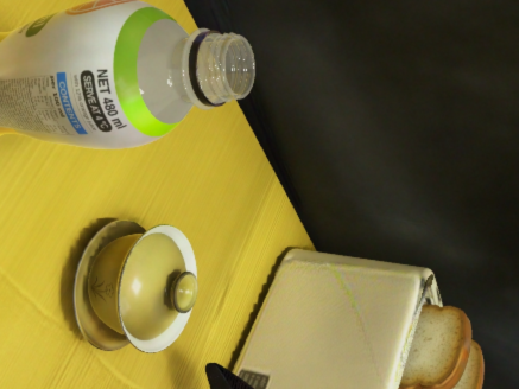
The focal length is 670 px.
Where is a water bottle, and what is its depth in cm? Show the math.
Location: (39, 84)
Endpoints: (71, 7), (71, 145)
Apparent size = 145 - 7 = 138 px
Physical size ≈ 6.0 cm
Distance = focal length * physical size / apparent size = 670 * 6.0 / 138 = 29.1 cm
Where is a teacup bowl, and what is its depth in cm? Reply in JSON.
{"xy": [115, 263], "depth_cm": 46.5}
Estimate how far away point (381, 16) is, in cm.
55.5
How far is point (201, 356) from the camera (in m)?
0.639
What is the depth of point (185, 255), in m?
0.513
